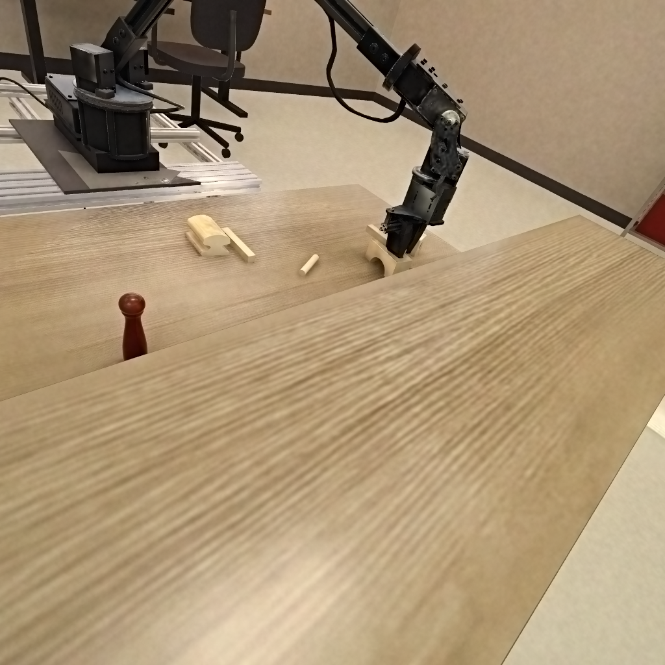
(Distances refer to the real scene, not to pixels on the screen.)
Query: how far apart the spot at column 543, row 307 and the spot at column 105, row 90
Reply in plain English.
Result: The estimated distance from the spot at column 105, row 90 to the spot at column 543, row 307 is 56.1 cm.
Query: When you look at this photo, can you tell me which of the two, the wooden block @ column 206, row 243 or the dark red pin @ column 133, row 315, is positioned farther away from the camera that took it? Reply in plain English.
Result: Of the wooden block @ column 206, row 243 and the dark red pin @ column 133, row 315, the one with the larger depth is the wooden block.
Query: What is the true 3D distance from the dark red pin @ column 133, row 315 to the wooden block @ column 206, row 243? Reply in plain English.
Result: The real-world distance between the dark red pin @ column 133, row 315 and the wooden block @ column 206, row 243 is approximately 19.9 cm.
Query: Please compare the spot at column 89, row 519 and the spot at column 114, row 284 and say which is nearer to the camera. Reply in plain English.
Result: In this photo, of the spot at column 89, row 519 and the spot at column 114, row 284, the one closer to the camera is the spot at column 89, row 519.
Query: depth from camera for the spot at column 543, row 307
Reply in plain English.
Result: Looking through the camera, the spot at column 543, row 307 is about 33.2 cm away.
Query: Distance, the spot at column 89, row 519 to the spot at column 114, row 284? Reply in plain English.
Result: The distance from the spot at column 89, row 519 to the spot at column 114, row 284 is 33.9 cm.
